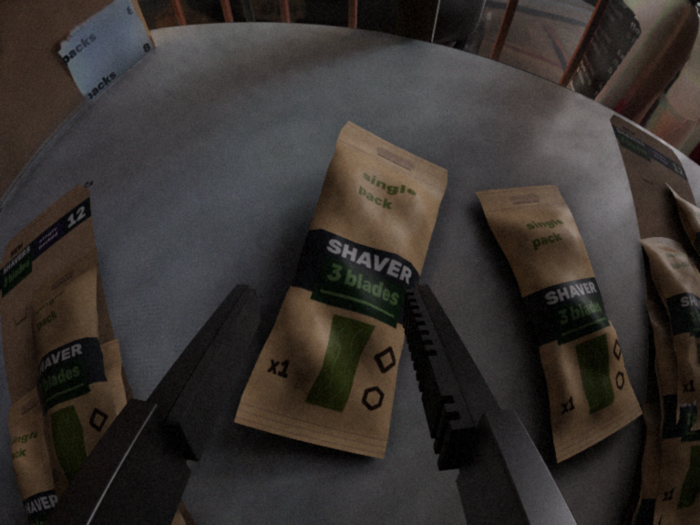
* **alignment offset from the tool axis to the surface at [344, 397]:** 0.003 metres right, then 0.048 metres down
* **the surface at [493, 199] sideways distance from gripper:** 0.089 metres right
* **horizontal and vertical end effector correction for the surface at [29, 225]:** 0.257 metres left, then 0.012 metres up
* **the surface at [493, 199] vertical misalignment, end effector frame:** 0.019 metres up
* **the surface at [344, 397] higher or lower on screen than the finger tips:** lower
